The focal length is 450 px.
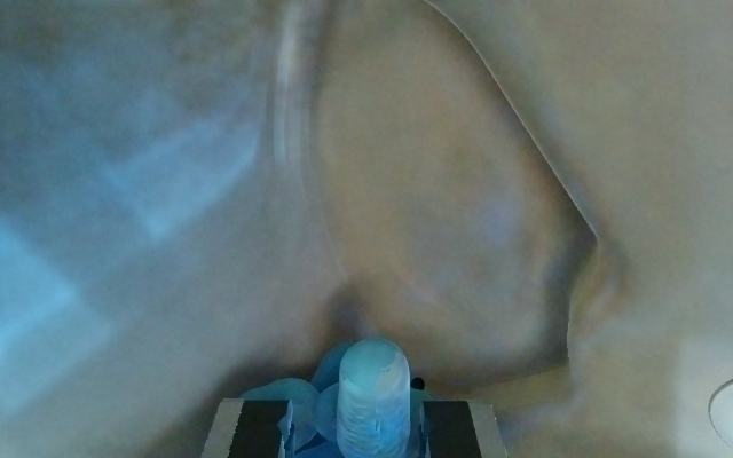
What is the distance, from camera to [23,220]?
66 mm

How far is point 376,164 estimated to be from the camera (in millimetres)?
107

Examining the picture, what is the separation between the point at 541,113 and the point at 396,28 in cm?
3.5

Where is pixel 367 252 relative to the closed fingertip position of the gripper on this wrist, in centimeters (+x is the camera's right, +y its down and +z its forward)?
(0.2, -3.5, 2.6)

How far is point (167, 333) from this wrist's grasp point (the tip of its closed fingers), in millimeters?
46

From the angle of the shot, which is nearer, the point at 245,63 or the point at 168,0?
the point at 168,0

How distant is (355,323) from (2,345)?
95 mm

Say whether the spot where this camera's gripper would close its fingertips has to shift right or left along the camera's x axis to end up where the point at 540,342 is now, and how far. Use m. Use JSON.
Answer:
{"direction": "right", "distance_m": 0.046}

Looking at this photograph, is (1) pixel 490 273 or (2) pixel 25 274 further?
(1) pixel 490 273

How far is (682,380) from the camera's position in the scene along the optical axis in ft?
0.255

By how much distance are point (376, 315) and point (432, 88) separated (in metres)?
0.082

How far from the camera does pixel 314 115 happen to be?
10.5 cm

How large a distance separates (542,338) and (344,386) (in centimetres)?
5.3

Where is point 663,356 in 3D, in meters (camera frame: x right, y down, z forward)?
(0.050, 0.022, 0.077)

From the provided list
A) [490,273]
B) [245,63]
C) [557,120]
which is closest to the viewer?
[557,120]

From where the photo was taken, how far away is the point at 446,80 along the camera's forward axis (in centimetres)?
8.4

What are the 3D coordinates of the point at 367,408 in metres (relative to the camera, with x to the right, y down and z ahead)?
(0.000, 0.035, 0.088)

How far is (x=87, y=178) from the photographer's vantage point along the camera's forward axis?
71mm

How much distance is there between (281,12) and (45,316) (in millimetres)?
67

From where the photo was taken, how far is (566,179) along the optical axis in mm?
67

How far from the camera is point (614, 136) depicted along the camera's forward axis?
59 millimetres

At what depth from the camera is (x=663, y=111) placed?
5.4cm

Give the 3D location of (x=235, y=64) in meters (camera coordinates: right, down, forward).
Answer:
(-0.024, -0.030, 0.084)

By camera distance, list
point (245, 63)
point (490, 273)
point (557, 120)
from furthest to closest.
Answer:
point (490, 273)
point (245, 63)
point (557, 120)

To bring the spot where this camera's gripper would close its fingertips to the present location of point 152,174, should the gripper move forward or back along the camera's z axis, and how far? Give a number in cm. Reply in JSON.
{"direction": "back", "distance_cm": 2.1}

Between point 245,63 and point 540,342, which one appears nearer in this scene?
point 245,63

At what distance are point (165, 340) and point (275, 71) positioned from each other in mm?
64
